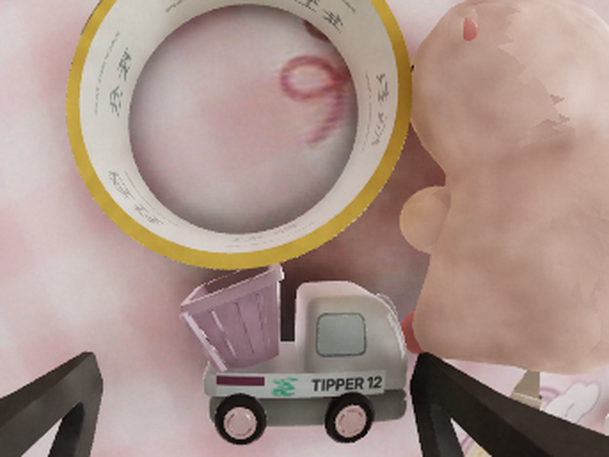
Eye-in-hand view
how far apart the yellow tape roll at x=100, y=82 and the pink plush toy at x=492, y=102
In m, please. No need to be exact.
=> 0.09
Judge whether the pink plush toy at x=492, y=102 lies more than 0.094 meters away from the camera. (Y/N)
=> N.
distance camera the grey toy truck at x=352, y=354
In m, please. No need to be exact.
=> 0.10
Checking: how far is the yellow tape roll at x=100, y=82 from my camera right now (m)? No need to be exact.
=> 0.09
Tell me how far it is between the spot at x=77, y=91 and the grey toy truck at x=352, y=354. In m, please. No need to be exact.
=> 0.09
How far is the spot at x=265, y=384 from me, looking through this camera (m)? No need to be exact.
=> 0.10
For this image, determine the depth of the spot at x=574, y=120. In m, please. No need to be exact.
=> 0.07
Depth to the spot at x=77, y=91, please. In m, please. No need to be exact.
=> 0.08
